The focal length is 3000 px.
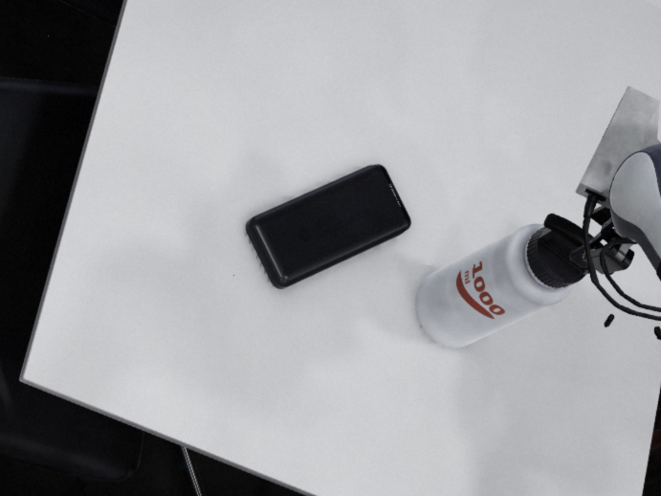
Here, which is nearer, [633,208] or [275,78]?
[633,208]

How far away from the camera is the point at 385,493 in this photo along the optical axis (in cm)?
329.8

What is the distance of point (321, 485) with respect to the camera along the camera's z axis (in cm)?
326.1

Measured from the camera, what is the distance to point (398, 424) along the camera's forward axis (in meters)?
3.331

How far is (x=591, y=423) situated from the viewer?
3461 mm

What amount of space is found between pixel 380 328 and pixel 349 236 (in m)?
0.109

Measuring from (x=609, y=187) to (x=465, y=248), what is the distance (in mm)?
492

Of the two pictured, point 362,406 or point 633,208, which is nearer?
point 633,208

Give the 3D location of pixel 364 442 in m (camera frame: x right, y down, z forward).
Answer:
(0.038, 0.214, 3.303)

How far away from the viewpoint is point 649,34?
12.030 ft

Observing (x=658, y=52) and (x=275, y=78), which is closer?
(x=275, y=78)

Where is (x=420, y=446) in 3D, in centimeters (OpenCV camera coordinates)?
(10.0, 22.0, 333.8)

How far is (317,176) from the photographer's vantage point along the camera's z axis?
3.370 m

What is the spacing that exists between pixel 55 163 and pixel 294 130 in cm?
30.9

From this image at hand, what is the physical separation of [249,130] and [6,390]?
1.325 feet

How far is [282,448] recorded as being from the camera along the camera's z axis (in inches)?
127.95

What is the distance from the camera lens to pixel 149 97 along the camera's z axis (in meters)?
3.291
